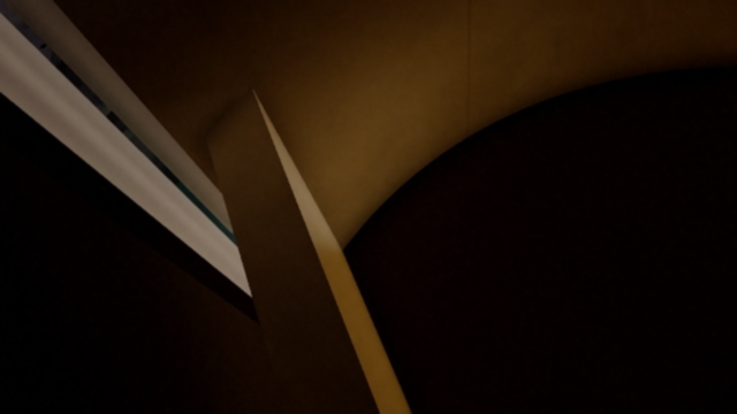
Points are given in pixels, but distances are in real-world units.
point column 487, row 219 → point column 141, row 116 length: 138 mm.
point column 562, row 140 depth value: 205 mm.
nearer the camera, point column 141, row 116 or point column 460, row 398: Point column 141, row 116.
